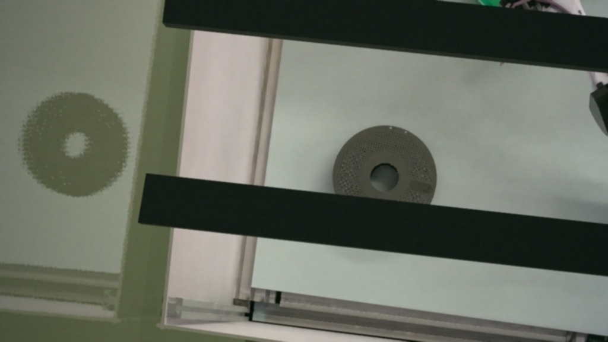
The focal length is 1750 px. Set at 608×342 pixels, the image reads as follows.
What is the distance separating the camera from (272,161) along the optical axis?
3.460 metres

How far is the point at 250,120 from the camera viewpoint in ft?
11.064

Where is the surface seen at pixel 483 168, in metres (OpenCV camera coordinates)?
(0.351, -0.004, 3.434)

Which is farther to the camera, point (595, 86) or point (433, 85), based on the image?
point (433, 85)

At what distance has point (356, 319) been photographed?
11.396 feet

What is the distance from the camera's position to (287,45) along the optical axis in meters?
3.478

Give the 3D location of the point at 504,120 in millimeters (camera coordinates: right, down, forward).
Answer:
(393, -98, 3440)

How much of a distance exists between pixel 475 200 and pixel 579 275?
249 millimetres

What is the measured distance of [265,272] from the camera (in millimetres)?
3442

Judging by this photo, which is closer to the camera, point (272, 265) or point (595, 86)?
point (595, 86)

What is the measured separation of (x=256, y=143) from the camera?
11.451 feet

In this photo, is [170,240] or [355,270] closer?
[170,240]

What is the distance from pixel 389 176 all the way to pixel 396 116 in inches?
4.70

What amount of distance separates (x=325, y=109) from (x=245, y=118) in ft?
0.746

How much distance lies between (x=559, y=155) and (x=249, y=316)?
694 mm

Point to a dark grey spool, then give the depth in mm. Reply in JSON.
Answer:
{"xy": [380, 138], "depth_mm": 3448}

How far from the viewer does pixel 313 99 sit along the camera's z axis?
3466 millimetres

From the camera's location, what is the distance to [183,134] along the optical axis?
8.259 feet
